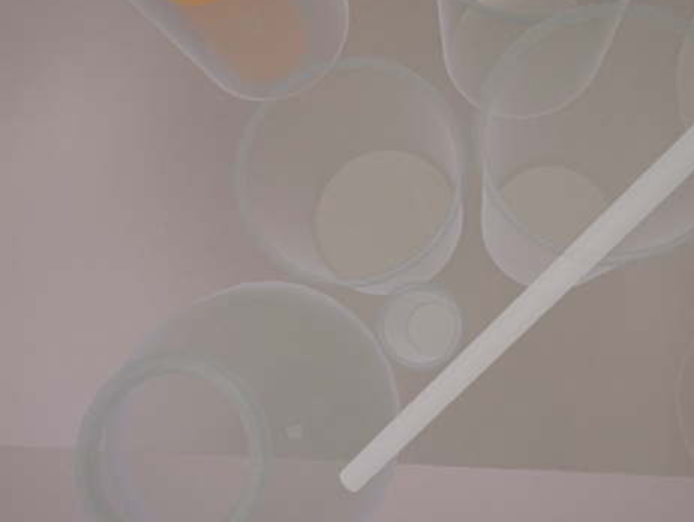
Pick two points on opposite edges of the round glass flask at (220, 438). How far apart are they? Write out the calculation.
Physical size ~ 6.1 cm
Opposite edges: (75, 482), (396, 386)
Size in the image = sqrt((396 - 75)**2 + (482 - 386)**2) = 335 px
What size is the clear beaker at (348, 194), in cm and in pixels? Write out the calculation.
Physical size ~ 5.0 cm
Opposite edges: (338, 288), (363, 57)
Size in the image = sqrt((363 - 338)**2 + (288 - 57)**2) = 232 px
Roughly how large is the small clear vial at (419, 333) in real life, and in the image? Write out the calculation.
Physical size ~ 2.0 cm
Opposite edges: (419, 281), (419, 372)
Size in the image = 372 - 281 = 91 px
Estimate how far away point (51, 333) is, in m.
0.184
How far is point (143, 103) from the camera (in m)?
0.190
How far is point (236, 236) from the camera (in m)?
0.178
